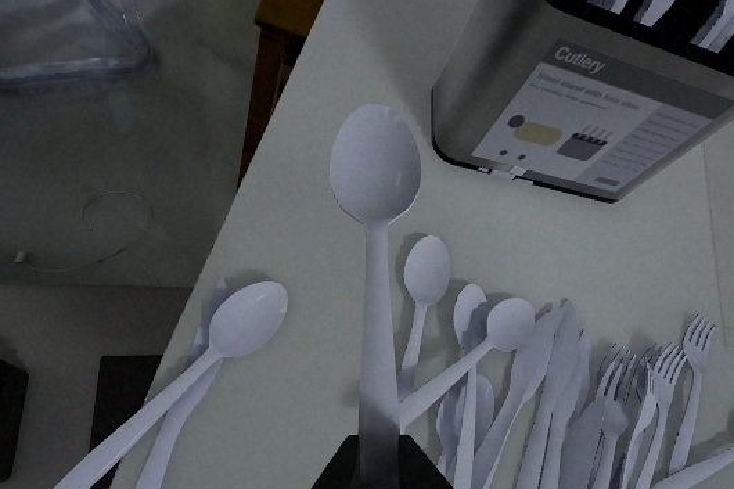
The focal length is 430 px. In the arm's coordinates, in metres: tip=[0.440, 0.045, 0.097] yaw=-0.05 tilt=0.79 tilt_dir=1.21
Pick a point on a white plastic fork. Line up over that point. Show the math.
White plastic fork: pixel (662, 412)
Spot straight below the gripper: (307, 462)
Offset right in the picture ≈ 0.235 m
Offset up in the picture ≈ 0.026 m
Picture right, in the arm's axes = (cos(yaw), sin(yaw)) = (cos(-0.05), sin(-0.05)) = (0.999, -0.050)
Picture up, in the arm's axes = (-sin(yaw), cos(yaw)) = (0.050, 0.999)
Move = offset right × picture right + offset up × picture up = 0.235 × (0.999, -0.050) + 0.026 × (0.050, 0.999) = (0.236, 0.014) m
Target = tip + move = (0.440, 0.045) + (0.236, 0.014) = (0.676, 0.059) m
Distance to move = √(0.236² + 0.014²) = 0.236 m
Already lined up (within 0.02 m)? 0.236 ≥ 0.02, so no
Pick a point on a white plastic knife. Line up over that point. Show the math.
White plastic knife: pixel (582, 461)
Spot straight below the gripper: (307, 462)
Offset right in the picture ≈ 0.166 m
Offset up in the picture ≈ -0.004 m
Picture right, in the arm's axes = (cos(yaw), sin(yaw)) = (cos(-0.05), sin(-0.05)) = (0.999, -0.050)
Picture up, in the arm's axes = (-sin(yaw), cos(yaw)) = (0.050, 0.999)
Move = offset right × picture right + offset up × picture up = 0.166 × (0.999, -0.050) + (-0.004) × (0.050, 0.999) = (0.166, -0.012) m
Target = tip + move = (0.440, 0.045) + (0.166, -0.012) = (0.606, 0.033) m
Distance to move = √(0.166² + (-0.012)²) = 0.166 m
Already lined up (within 0.02 m)? 0.166 ≥ 0.02, so no
